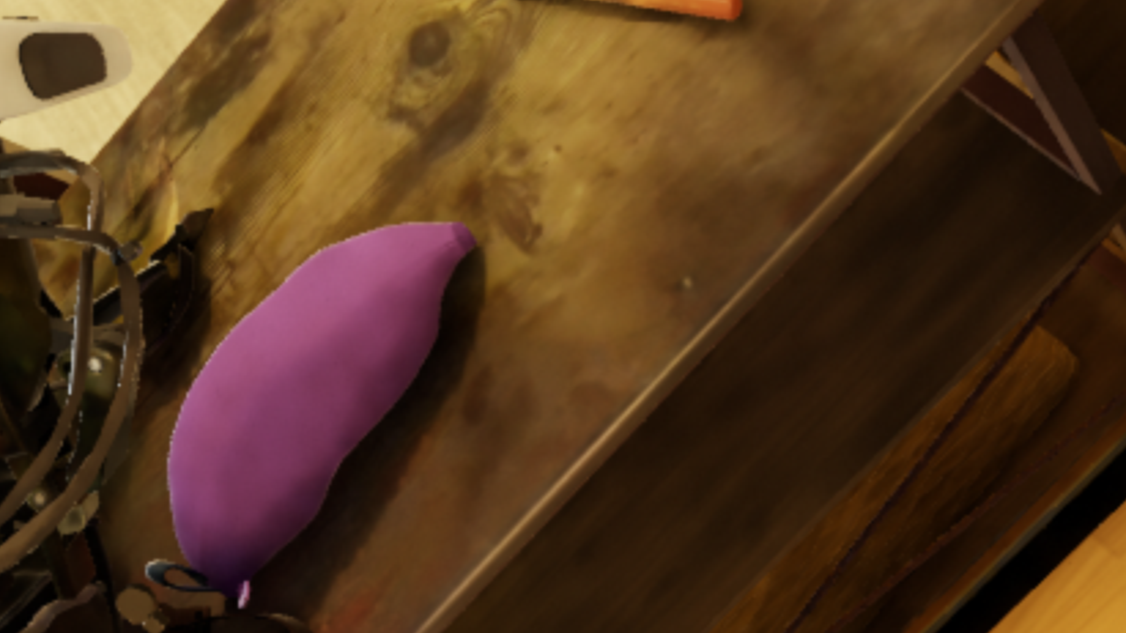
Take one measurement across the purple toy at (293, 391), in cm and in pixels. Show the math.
Real span ≈ 8.2 cm
Edges: (222, 340), (360, 440)
Span in pixels = √((360 − 222)² + (440 − 340)²) = 170 px
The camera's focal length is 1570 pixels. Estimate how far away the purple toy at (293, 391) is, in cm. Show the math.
Depth = focal length × real span / span in pixels = 1570 × 8.2 / 170 = 75.7 cm
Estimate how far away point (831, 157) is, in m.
0.666
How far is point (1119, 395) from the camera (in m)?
1.159
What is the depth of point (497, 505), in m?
0.703
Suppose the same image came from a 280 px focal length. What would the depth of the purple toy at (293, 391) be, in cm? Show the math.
Depth = focal length × real span / span in pixels = 280 × 8.2 / 170 = 13.5 cm
